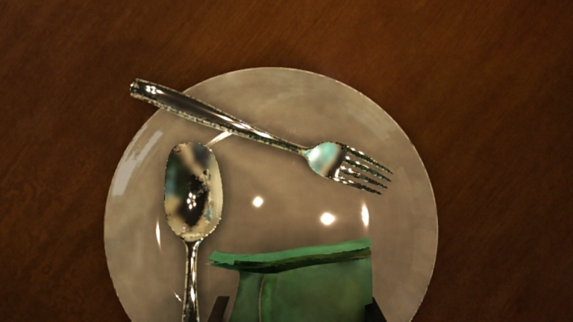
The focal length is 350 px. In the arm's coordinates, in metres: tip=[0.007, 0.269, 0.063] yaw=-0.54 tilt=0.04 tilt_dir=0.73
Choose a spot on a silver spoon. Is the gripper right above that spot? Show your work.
Silver spoon: at (201, 191)
Going straight down, the gripper lands at: (293, 269)
Offset right in the image ≈ -0.066 m
Offset up in the image ≈ 0.057 m
Image right, in the arm's axes = (cos(yaw), sin(yaw)) = (cos(-0.54), sin(-0.54)) = (0.858, -0.514)
Image up, in the arm's axes = (-sin(yaw), cos(yaw)) = (0.514, 0.858)
Move = offset right × image right + offset up × image up = -0.066 × (0.858, -0.514) + 0.057 × (0.514, 0.858) = (-0.027, 0.083) m
Target = tip + move = (0.007, 0.269) + (-0.027, 0.083) = (-0.020, 0.352) m
Length of the move = √((-0.027)² + 0.083²) = 0.087 m
Lined up (within 0.02 m)? 0.087 ≥ 0.02, so no
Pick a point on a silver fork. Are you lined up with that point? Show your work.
Silver fork: at (168, 100)
Going straight down, the gripper lands at: (293, 269)
Offset right in the image ≈ -0.080 m
Offset up in the image ≈ 0.119 m
Image right, in the arm's axes = (cos(yaw), sin(yaw)) = (cos(-0.54), sin(-0.54)) = (0.858, -0.514)
Image up, in the arm's axes = (-sin(yaw), cos(yaw)) = (0.514, 0.858)
Move = offset right × image right + offset up × image up = -0.080 × (0.858, -0.514) + 0.119 × (0.514, 0.858) = (-0.007, 0.143) m
Target = tip + move = (0.007, 0.269) + (-0.007, 0.143) = (0.000, 0.412) m
Length of the move = √((-0.007)² + 0.143²) = 0.143 m
Lined up (within 0.02 m)? 0.143 ≥ 0.02, so no
